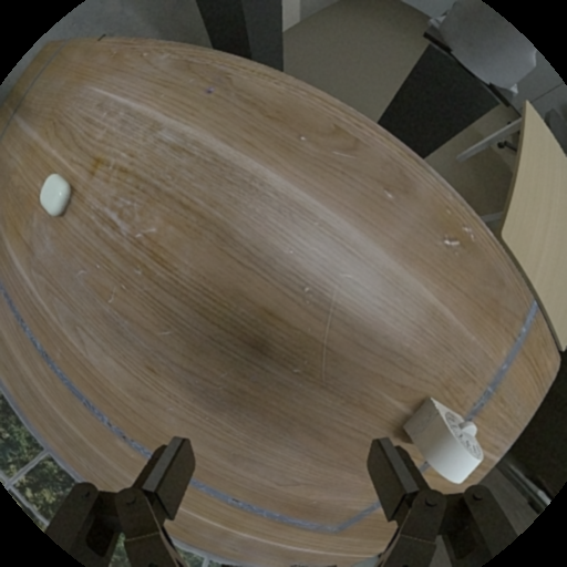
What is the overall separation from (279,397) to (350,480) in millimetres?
163

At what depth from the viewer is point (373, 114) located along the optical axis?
3.253 feet

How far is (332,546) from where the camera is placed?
236mm

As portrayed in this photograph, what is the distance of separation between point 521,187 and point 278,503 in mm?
949

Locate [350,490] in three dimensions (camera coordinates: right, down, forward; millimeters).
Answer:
(87, 269, 219)

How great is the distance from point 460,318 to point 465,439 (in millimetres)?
125

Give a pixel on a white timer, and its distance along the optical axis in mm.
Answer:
(435, 420), 175 mm

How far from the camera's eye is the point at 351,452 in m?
0.213

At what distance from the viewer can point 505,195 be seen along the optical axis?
3.300 feet

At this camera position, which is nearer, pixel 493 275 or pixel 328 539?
pixel 493 275

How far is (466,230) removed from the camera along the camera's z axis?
192 millimetres

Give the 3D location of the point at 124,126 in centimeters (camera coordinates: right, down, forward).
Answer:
(-18.1, -17.8, 18.7)

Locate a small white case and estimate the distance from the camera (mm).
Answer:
[55,200], 173 mm

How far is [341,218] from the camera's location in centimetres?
19.4

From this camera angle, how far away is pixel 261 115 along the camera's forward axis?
186 mm

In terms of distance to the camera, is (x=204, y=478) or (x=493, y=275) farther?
(x=204, y=478)

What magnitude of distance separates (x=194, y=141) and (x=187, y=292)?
0.476 ft

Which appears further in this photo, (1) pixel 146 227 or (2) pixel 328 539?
(2) pixel 328 539

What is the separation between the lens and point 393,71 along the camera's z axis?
95.5 cm
